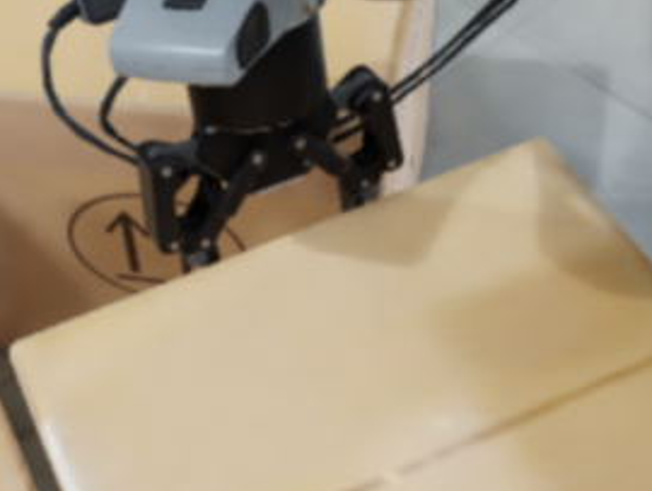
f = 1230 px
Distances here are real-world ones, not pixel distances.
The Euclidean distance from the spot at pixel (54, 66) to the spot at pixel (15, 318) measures 0.276 m.
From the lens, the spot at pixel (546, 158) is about 0.735 m away.
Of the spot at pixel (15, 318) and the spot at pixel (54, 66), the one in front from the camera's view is the spot at pixel (54, 66).
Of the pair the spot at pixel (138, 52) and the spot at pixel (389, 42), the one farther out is the spot at pixel (389, 42).
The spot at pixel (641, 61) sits 1.296 m from the camera.
